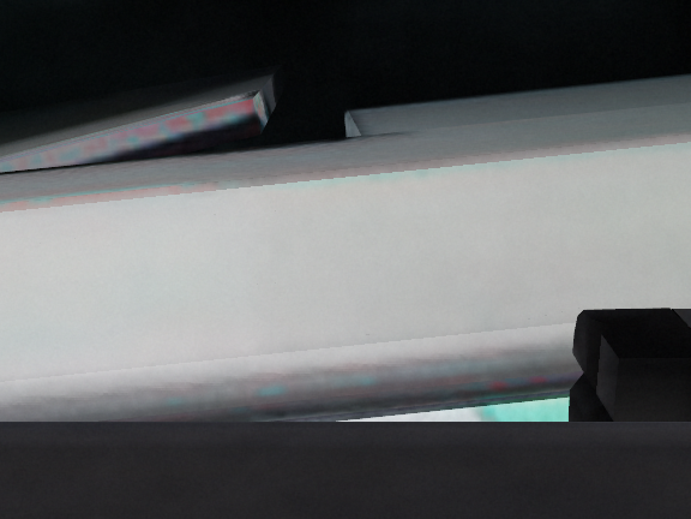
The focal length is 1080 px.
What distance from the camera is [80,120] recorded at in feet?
2.454

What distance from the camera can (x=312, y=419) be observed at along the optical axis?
315mm

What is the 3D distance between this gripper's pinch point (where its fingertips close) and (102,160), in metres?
0.372

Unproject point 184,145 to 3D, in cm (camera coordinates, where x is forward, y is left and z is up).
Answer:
(47.8, 7.1, 5.0)

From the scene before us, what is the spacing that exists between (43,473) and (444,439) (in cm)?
2.4

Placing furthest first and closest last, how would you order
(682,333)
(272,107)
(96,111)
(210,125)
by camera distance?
(96,111) > (272,107) > (210,125) > (682,333)

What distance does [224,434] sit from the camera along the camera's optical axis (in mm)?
68

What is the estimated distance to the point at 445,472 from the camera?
0.204 ft

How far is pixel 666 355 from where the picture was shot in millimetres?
105

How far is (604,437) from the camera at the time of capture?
0.221ft

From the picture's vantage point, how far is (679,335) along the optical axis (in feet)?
0.361

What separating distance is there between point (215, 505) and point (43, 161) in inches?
17.41

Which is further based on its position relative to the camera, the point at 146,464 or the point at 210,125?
the point at 210,125

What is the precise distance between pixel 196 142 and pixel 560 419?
0.227 metres

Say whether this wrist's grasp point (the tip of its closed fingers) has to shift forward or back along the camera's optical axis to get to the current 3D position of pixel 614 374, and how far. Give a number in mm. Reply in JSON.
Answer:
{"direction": "back", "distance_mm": 18}

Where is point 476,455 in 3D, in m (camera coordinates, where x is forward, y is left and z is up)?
(0.064, -0.008, -0.012)

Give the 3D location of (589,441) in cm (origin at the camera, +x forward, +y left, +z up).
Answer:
(6.7, -1.5, -1.1)

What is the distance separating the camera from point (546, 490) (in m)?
0.061

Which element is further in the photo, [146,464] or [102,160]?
[102,160]

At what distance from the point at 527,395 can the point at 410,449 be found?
10.25 inches

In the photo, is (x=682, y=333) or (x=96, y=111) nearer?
(x=682, y=333)

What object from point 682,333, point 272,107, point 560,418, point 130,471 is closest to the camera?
point 130,471

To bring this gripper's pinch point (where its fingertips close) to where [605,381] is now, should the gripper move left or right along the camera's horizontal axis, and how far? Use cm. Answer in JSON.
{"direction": "right", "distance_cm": 3.9}

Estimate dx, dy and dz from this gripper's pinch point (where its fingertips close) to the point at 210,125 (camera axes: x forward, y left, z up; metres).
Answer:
(0.352, 0.046, 0.071)

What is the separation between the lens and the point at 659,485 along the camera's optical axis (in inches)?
2.42
